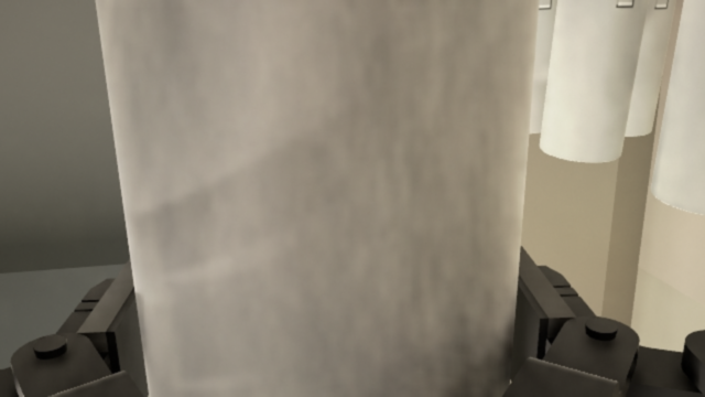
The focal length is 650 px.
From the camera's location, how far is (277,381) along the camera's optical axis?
0.321 ft

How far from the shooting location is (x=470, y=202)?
9.6cm

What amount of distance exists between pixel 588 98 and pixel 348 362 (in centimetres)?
52.9

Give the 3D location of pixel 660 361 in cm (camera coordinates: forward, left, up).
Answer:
(10.8, -5.2, -2.7)

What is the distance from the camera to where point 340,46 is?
0.268 feet

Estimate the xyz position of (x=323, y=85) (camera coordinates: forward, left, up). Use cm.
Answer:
(8.3, 0.4, 1.5)

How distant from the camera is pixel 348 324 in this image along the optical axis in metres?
0.10

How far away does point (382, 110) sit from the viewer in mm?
85

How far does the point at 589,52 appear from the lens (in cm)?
55.5

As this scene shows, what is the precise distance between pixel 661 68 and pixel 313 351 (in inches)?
28.05

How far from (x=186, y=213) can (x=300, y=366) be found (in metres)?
0.03

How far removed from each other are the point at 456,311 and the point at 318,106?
0.131 ft

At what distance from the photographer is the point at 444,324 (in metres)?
0.10

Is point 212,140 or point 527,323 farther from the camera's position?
point 527,323

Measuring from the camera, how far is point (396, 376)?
3.91 inches

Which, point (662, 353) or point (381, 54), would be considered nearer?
point (381, 54)

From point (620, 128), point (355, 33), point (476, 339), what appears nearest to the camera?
point (355, 33)

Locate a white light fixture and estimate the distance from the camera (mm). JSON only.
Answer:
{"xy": [607, 32], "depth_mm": 545}
